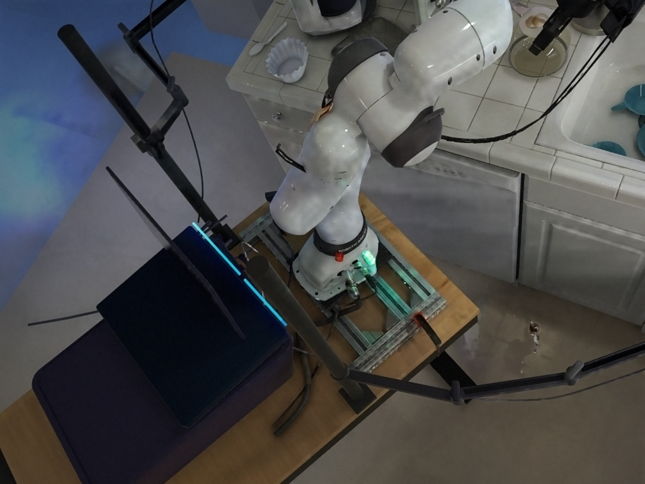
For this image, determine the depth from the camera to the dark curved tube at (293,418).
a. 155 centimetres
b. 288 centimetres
a. 155 centimetres
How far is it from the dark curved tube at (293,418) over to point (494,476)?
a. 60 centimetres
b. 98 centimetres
b. 98 centimetres
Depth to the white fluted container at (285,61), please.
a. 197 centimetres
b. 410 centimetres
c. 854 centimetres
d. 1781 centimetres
a. 197 centimetres
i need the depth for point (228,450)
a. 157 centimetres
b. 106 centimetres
a. 157 centimetres
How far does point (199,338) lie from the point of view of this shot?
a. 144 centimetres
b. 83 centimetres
a. 144 centimetres
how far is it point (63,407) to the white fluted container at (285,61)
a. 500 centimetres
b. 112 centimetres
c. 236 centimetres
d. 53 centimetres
b. 112 centimetres
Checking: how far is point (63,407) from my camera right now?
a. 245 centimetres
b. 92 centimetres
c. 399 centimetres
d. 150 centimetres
d. 150 centimetres
